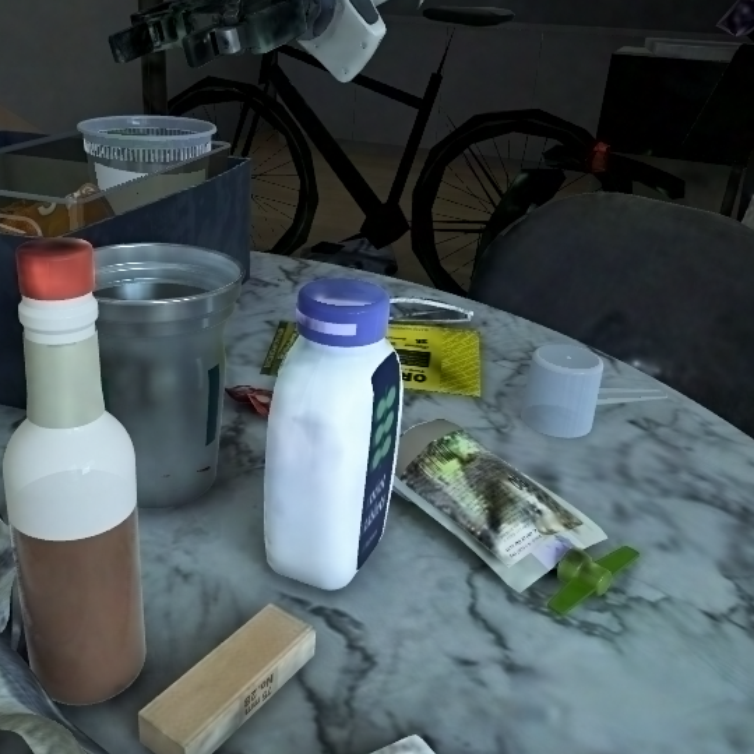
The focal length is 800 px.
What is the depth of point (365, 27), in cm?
70.7
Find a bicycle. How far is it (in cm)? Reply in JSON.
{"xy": [601, 154], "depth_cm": 230.7}
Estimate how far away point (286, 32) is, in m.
0.604
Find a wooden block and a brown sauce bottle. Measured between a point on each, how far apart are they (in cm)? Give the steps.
Wooden block: pixel (175, 719), depth ~ 28.5 cm
Brown sauce bottle: pixel (80, 624), depth ~ 28.8 cm
Difference in the image plane ~ 4.8 cm
Depth difference = 28.8 - 28.5 = 0.3 cm
Straight-line distance = sqrt(difference in the image plane**2 + depth difference**2) = sqrt(4.8**2 + 0.3**2) = 4.8 cm
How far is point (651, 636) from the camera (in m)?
0.357
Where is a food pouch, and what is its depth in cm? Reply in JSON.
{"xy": [501, 527], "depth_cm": 39.8}
